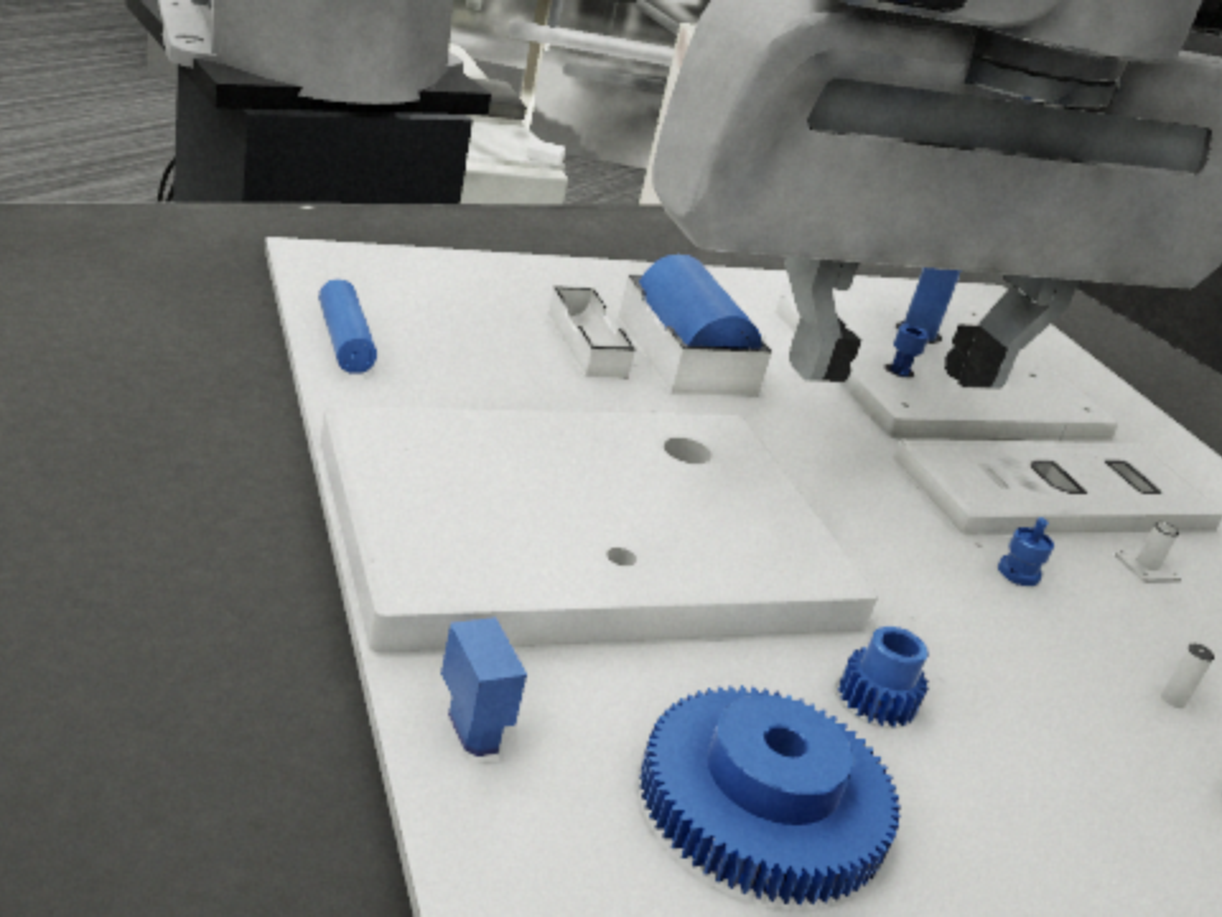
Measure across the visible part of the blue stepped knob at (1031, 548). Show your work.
True size ≈ 2.3 cm
Edges: (1013, 582), (1046, 522)
Apparent size = sqrt((1046 - 1013)^2 + (582 - 522)^2) = 68 px
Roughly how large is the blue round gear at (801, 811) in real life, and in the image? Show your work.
True size ≈ 6.1 cm
Edges: (649, 735), (885, 853)
Apparent size = sqrt((885 - 649)^2 + (853 - 735)^2) = 264 px
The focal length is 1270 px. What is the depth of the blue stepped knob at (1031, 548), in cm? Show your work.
Distance from the camera = focal length * true size / apparent size = 1270 * 2.3 / 68 = 43.0 cm
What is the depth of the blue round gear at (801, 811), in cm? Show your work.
Distance from the camera = focal length * true size / apparent size = 1270 * 6.1 / 264 = 29.3 cm
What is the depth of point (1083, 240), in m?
0.405
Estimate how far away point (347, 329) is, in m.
0.455
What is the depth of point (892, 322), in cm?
57.6
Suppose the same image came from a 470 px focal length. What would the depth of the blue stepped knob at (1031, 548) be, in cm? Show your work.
Distance from the camera = focal length * true size / apparent size = 470 * 2.3 / 68 = 15.9 cm
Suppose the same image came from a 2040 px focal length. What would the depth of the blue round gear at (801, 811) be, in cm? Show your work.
Distance from the camera = focal length * true size / apparent size = 2040 * 6.1 / 264 = 47.1 cm
